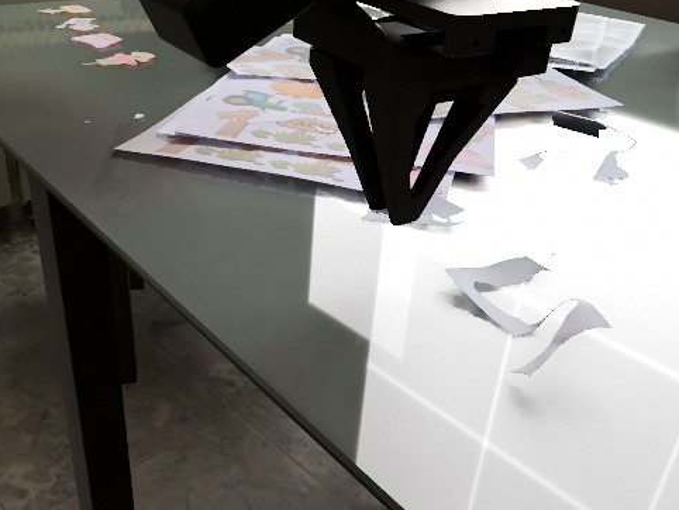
Which one is closer up, the white paper scrap @ column 520, row 266 or the sticker sheet @ column 230, row 102? Format: JSON
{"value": "white paper scrap"}

Measure the straight-line distance from the sticker sheet @ column 230, row 102 to the spot at pixel column 275, row 261. Use centimetres. Roughly is fine. Format: JSON
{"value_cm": 22}

Compute the depth difference, the spot at pixel column 275, row 261 minus the spot at pixel column 540, row 405. Use centimetres. Roughly is fine. Format: JSON
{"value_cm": 8}

how far apart the white paper scrap @ column 520, row 266 and the spot at pixel column 316, row 423
Use centimetres. Roughly is fine. Format: JSON
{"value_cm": 15}

How far off is the spot at pixel column 540, row 405 from the spot at pixel column 303, row 379, in centimetres? Roughly is fine. Format: JSON
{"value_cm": 9}

How far does the spot at pixel column 241, row 0 lie from the point of view of this shot, in centimetres? Roughly is fine. Format: JSON
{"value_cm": 21}

Please determine how far apart the spot at pixel column 117, row 168 and the spot at pixel column 309, row 145 are. Use centimetres. Roughly is fine. Format: JSON
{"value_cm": 12}

Which one is more in the foreground, the spot at pixel column 316, row 423 or the spot at pixel column 309, row 145? Format: JSON
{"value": "spot at pixel column 316, row 423"}

